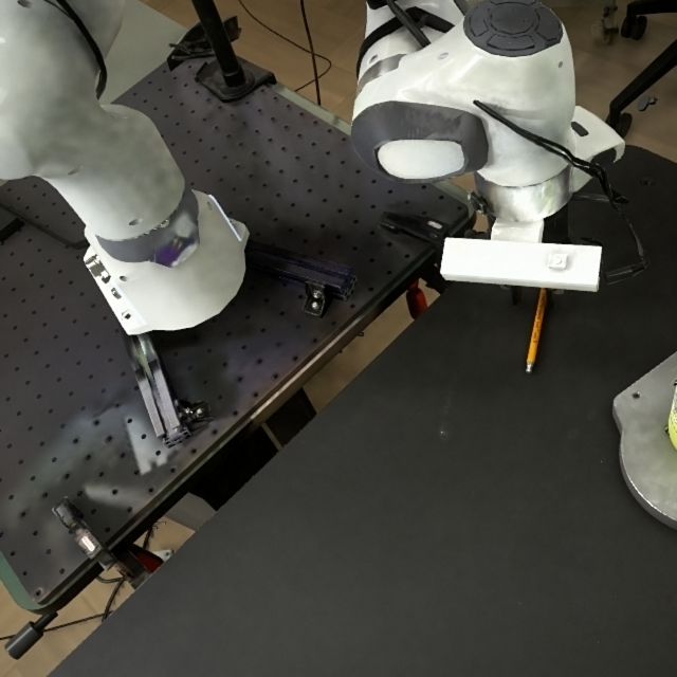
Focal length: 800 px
**In this picture, how far from the camera is the spot at x=644, y=129? Answer in metres. Just the number.**
1.971

**In this picture, how far from the camera is the black chair at x=648, y=79? Answer in metres. Just the number.**
1.860

**In this picture, how far from the camera is the spot at x=609, y=76? Answer in metres. Just the number.**
2.096

